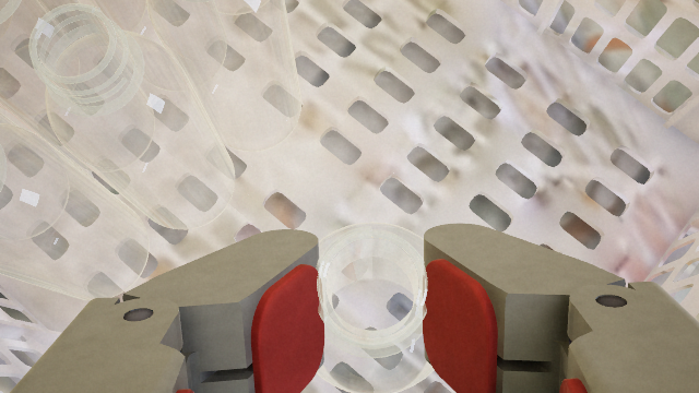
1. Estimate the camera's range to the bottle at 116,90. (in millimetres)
244 mm
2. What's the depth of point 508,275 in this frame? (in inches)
6.5 in
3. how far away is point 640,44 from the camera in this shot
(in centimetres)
36.7 cm
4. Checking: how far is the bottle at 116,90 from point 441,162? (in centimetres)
20.6 cm
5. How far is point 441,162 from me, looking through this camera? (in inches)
16.0 in
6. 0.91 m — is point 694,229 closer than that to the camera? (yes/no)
Yes
